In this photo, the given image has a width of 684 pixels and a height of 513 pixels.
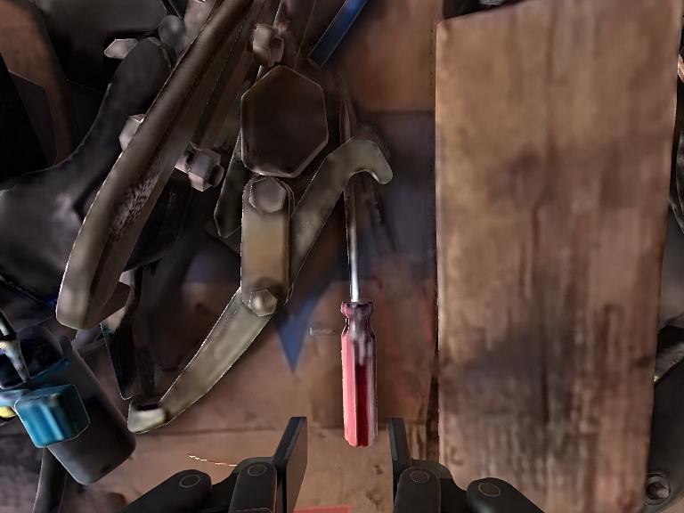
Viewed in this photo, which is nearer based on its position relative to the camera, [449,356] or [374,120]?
[449,356]

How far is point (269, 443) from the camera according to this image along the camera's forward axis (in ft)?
0.70

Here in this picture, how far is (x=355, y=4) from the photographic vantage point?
6.86 inches

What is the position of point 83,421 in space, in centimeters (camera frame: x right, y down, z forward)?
(-11.0, 7.0, 14.6)

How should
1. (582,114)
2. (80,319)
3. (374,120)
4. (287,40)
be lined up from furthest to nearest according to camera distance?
(374,120) → (287,40) → (582,114) → (80,319)

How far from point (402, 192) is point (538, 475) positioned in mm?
156

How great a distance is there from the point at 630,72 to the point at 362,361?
171 mm

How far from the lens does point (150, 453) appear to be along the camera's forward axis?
21.2 centimetres

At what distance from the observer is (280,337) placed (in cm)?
20.5

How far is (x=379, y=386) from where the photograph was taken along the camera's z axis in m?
0.21

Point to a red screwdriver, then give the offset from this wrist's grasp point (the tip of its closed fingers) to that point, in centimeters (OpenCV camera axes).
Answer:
[360, 401], offset (0.8, 0.1, 4.2)

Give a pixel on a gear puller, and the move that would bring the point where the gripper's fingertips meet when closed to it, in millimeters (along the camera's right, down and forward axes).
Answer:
[199,85], offset (-48, -134, -40)

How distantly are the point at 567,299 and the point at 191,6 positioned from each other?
187 millimetres

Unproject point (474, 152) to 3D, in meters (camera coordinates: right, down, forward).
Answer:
(0.059, -0.046, 0.153)

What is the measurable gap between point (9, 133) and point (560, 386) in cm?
26.1

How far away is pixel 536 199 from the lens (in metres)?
0.15

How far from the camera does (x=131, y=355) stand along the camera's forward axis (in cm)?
18.2

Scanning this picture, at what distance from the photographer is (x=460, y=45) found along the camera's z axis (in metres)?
0.15

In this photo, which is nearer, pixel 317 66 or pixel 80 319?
pixel 80 319
